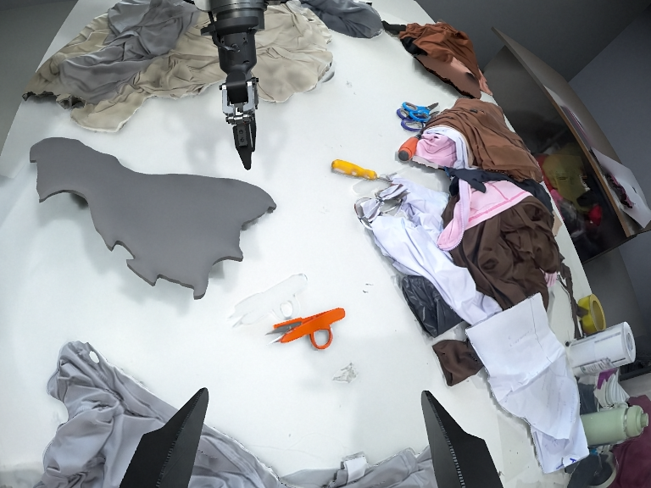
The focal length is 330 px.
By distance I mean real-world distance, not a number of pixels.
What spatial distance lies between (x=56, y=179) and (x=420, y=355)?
0.552m

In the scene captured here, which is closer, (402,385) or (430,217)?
(402,385)

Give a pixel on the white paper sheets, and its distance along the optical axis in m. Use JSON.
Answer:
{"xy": [543, 396], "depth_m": 0.512}

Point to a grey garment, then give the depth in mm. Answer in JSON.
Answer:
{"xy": [105, 67], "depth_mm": 431}

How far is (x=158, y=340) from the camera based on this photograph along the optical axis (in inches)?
13.72

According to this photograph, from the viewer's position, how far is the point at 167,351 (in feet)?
1.140

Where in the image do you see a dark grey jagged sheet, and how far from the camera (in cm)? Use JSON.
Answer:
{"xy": [189, 218], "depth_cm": 35.3}

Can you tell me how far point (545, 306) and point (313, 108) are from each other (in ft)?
2.012

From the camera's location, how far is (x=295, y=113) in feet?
1.972

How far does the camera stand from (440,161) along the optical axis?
65.1 centimetres

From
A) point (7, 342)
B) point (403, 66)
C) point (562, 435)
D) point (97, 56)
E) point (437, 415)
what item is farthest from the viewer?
point (403, 66)

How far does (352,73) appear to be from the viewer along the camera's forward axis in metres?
0.750

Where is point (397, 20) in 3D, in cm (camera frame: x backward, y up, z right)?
(-108.7, 87.9, 28.2)

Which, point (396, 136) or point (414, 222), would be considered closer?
point (414, 222)

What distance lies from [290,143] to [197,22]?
1.033ft

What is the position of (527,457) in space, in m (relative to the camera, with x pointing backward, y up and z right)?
(-0.471, -0.414, 0.393)

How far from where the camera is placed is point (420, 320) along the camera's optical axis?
50.4cm

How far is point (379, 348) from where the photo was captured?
45.8 centimetres

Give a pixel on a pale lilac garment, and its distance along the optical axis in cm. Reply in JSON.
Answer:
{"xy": [408, 237], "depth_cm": 50.5}

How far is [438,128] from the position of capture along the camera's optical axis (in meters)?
0.650

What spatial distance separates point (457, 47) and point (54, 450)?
133.7 cm
